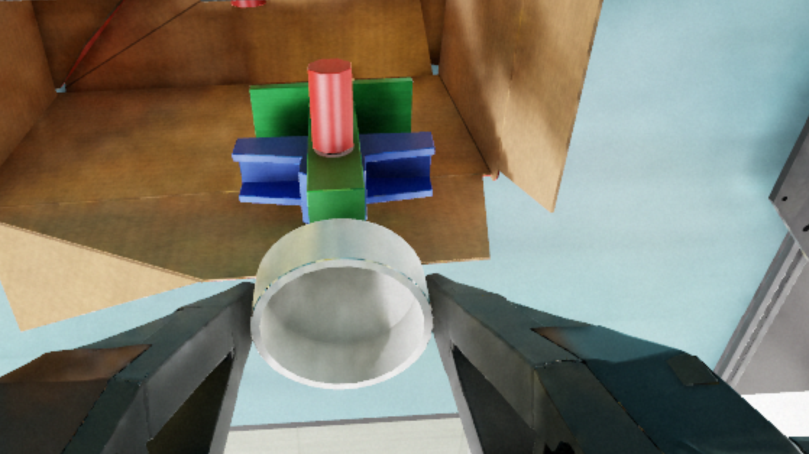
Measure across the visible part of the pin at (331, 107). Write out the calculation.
Real size ≈ 2.9 cm
Opposite edges: (329, 59), (333, 154)
Apparent size = √((333 − 329)² + (154 − 59)²) = 95 px
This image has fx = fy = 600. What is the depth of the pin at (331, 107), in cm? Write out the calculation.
Depth = focal length × real size ÷ apparent size = 600 × 2.9 ÷ 95 = 18.3 cm
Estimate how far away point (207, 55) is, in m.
0.367
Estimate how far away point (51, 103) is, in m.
0.362
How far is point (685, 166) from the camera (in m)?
0.443
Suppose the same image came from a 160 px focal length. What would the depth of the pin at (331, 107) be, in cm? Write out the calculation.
Depth = focal length × real size ÷ apparent size = 160 × 2.9 ÷ 95 = 4.9 cm
